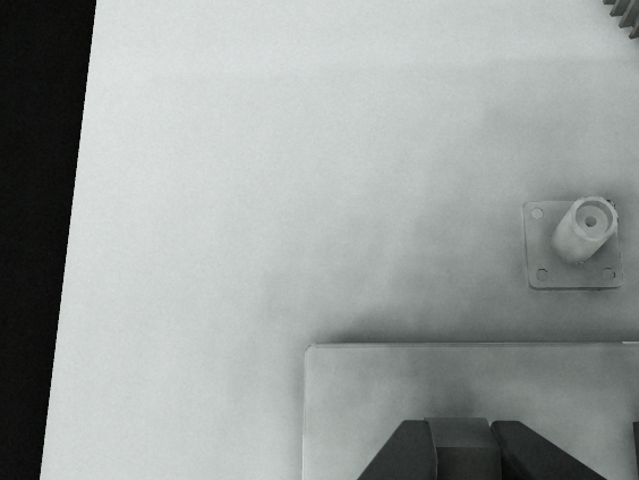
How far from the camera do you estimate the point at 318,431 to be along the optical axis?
0.12 meters

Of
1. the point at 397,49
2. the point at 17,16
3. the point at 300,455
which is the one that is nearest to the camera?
the point at 300,455

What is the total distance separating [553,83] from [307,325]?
0.234 feet

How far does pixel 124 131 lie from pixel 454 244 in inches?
2.91

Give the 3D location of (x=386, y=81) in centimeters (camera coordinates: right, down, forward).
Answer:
(1.4, -3.4, 15.2)

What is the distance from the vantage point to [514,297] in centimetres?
13.6

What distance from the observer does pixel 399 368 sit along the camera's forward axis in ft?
0.41

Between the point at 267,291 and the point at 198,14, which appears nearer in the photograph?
the point at 267,291

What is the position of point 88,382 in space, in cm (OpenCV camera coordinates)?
(-4.4, 2.8, 13.9)

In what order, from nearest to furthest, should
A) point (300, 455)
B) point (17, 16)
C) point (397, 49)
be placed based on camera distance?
1. point (300, 455)
2. point (397, 49)
3. point (17, 16)

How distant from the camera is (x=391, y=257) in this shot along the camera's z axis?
141 mm

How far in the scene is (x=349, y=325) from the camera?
0.452 feet

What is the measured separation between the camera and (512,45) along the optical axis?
15.2 cm

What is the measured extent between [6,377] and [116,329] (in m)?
0.03

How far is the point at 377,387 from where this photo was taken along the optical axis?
12.6 cm

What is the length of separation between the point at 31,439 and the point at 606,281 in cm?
11.7

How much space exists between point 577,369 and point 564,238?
0.02 m

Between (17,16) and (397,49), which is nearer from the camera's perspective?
(397,49)

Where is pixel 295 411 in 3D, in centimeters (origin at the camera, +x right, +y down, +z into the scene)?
(-0.5, 3.2, 13.4)

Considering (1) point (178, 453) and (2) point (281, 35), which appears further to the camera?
(2) point (281, 35)

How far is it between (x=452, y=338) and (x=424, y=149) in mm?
39

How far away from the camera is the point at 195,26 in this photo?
16.1cm

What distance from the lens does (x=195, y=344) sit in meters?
0.14
